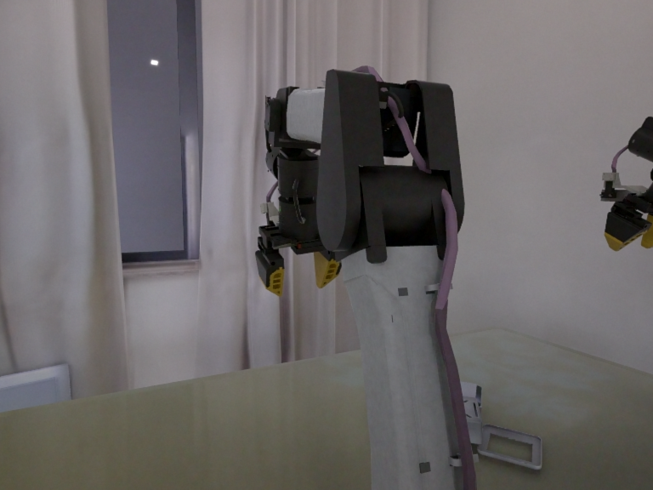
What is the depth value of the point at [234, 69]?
Close to 1.50 meters.
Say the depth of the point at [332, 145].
I'd say 0.27 meters.
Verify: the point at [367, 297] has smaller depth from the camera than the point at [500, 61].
Yes
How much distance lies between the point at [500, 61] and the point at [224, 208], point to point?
~1.22 meters
